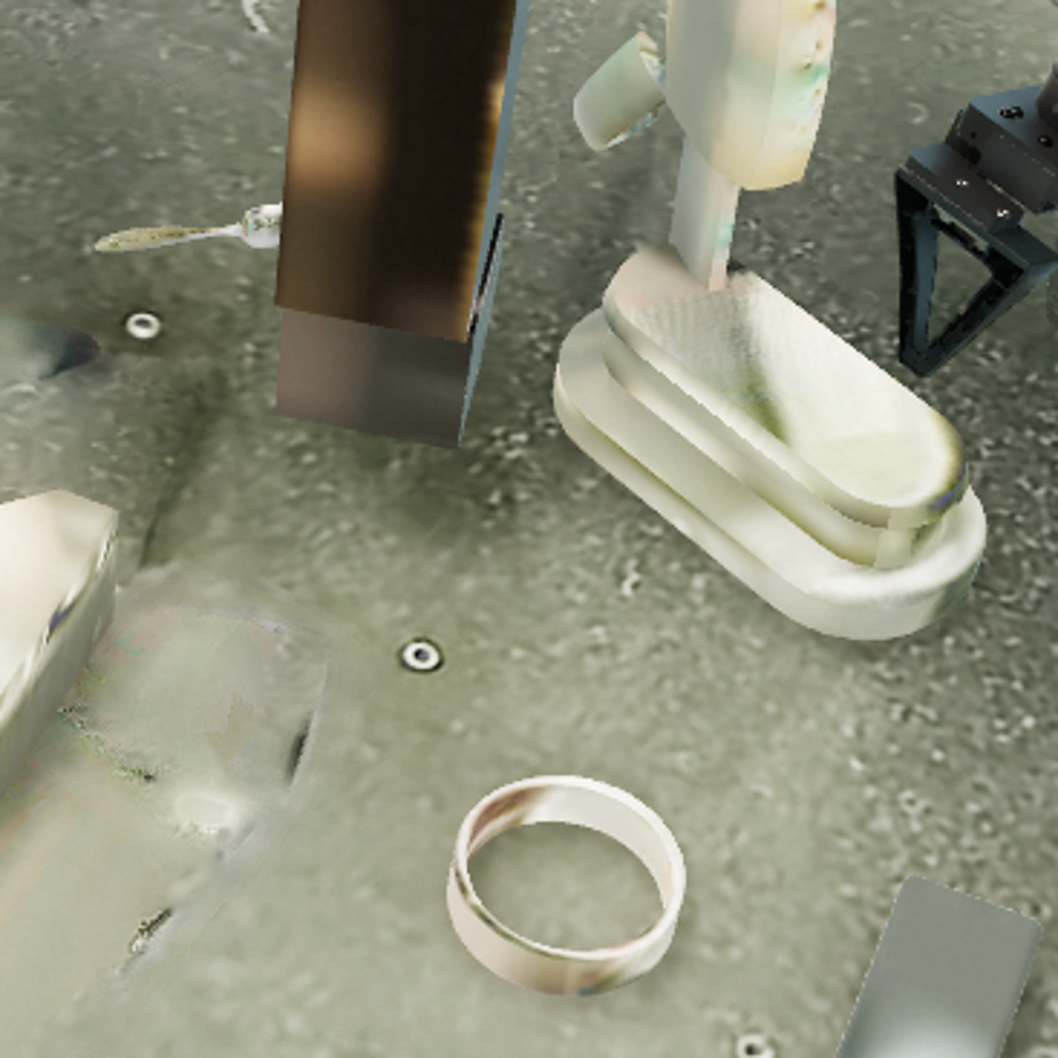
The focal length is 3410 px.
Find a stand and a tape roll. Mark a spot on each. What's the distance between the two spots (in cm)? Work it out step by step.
Stand: at (823, 531), depth ≈ 135.5 cm
Tape roll: at (638, 952), depth ≈ 122.9 cm
Difference in the image plane ≈ 18.0 cm
Depth difference = 135.5 - 122.9 = 12.6 cm
Distance = √(difference in the image plane² + depth difference²) = √(18.0² + 12.6²) = 22.0 cm
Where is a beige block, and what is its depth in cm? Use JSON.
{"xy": [24, 586], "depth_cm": 127.3}
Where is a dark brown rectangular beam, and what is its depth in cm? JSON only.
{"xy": [433, 148], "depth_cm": 113.5}
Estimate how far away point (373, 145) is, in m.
1.140
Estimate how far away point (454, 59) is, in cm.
110.5
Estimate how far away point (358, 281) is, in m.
1.187
